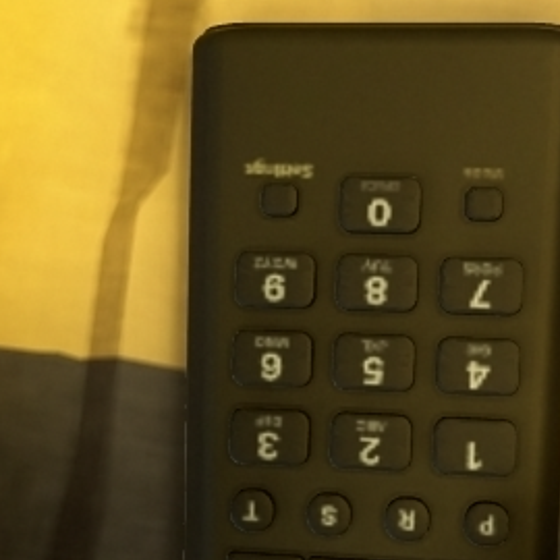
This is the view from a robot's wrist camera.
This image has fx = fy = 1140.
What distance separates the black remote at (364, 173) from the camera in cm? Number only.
14.1
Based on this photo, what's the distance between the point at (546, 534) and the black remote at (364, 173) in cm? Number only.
4.9
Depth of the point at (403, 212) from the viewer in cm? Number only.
13.8
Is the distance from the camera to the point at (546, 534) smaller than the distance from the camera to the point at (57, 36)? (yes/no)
Yes
